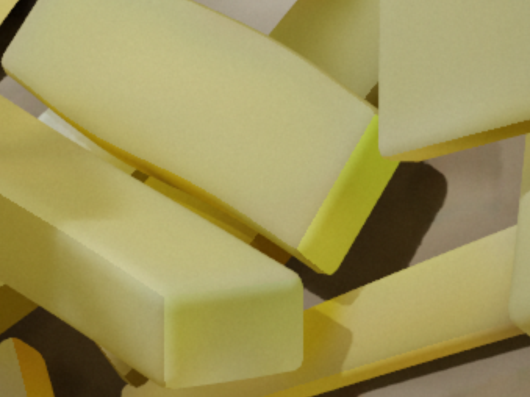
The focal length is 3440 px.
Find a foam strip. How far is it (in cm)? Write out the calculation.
Pixel: (224, 108)
Opposite edges: (160, 181), (248, 25)
Span in pixels = √((248 - 160)² + (181 - 25)²) = 179 px
True span ≈ 2.7 cm
Depth = focal length · true span / span in pixels = 3440 · 2.7 / 179 = 51.9 cm
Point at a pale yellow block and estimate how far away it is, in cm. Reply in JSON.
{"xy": [78, 246], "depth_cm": 49.6}
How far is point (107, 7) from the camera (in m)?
0.55
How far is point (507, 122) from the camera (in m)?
0.45
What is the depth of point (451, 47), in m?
0.46
